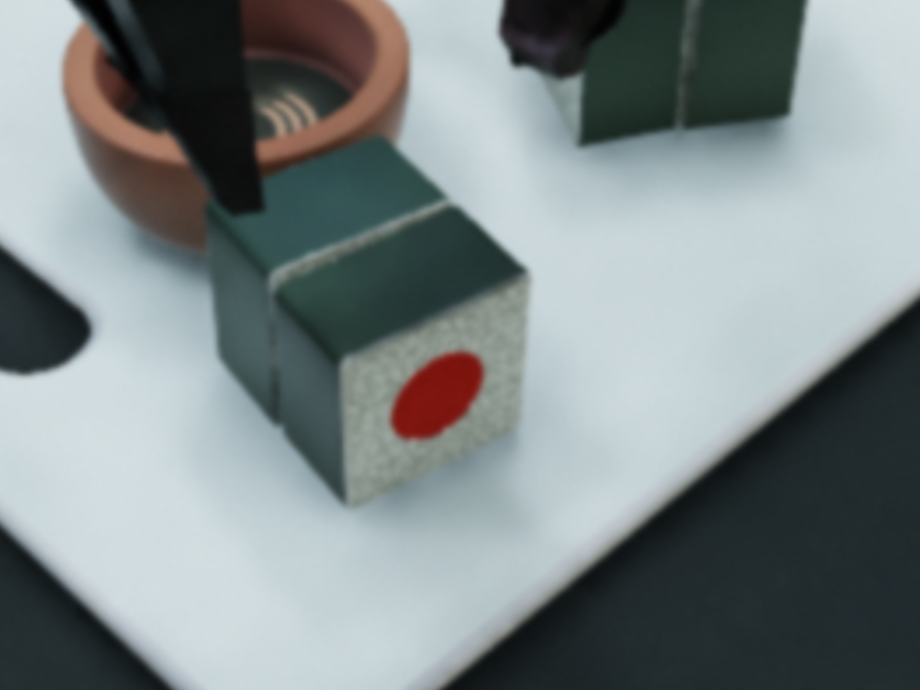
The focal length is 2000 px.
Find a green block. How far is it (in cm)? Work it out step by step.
Pixel: (288, 232)
Edges: (217, 348), (382, 136)
Apparent size = √((382 - 217)² + (348 - 136)²) = 269 px
True size ≈ 4.8 cm
Depth = focal length · true size / apparent size = 2000 · 4.8 / 269 = 35.7 cm
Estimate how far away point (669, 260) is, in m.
0.378
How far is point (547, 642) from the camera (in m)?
0.325
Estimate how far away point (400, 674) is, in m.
0.316
